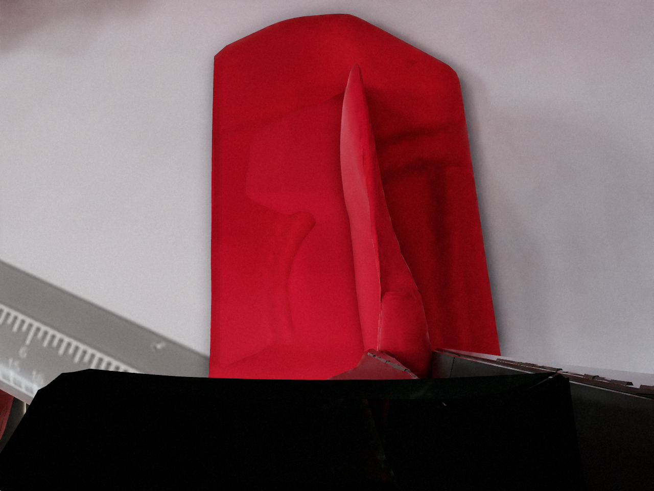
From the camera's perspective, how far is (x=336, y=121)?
14.0 cm

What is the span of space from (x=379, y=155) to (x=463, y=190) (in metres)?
0.026

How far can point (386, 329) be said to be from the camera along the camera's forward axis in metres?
0.089

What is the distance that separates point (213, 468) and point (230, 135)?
13.0 centimetres

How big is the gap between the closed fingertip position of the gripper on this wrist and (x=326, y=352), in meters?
0.040

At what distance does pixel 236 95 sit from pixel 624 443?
0.137m

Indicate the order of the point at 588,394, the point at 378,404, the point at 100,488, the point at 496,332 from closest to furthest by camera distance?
the point at 100,488
the point at 588,394
the point at 378,404
the point at 496,332

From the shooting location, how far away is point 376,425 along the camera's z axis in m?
0.093

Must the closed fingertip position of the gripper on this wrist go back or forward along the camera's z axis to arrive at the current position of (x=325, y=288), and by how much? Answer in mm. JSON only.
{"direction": "forward", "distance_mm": 38}

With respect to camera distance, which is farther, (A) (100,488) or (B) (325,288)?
(B) (325,288)

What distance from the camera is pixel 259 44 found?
15.0cm

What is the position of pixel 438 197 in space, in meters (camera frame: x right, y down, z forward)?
(0.032, -0.014, 0.134)

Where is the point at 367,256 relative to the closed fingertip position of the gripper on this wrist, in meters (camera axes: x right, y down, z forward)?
(-0.005, -0.016, 0.026)

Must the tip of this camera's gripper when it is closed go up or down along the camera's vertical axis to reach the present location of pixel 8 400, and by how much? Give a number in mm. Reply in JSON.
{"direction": "down", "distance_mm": 169}

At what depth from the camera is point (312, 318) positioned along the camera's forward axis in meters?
0.130

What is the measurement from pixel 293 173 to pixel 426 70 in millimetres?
50

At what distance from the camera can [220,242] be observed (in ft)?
0.460

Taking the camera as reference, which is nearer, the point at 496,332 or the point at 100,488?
the point at 100,488

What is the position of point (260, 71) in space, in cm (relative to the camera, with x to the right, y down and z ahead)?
(-2.1, -5.4, 14.7)

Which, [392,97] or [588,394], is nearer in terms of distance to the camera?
[588,394]

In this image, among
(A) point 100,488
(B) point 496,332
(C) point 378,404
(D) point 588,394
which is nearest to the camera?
(A) point 100,488

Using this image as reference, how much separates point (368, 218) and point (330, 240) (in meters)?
0.025

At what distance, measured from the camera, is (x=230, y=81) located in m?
0.148

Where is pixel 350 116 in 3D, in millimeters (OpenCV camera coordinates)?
(5, -30, 108)

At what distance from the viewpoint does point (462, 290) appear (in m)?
0.129

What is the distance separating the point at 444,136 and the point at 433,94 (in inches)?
0.55

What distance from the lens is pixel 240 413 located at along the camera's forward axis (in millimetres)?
29
